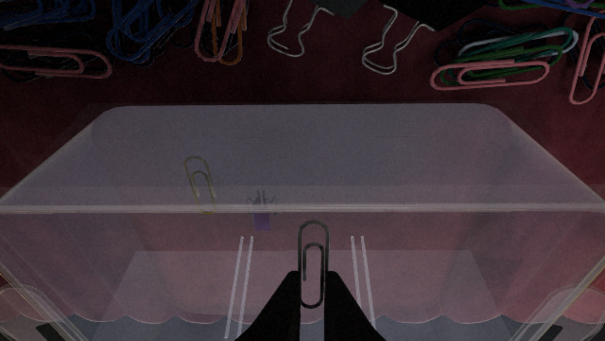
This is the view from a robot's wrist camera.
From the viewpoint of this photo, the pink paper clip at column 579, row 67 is 11 cm away.
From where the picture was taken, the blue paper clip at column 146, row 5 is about 9 cm away.
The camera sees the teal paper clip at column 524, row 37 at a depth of 10 cm.
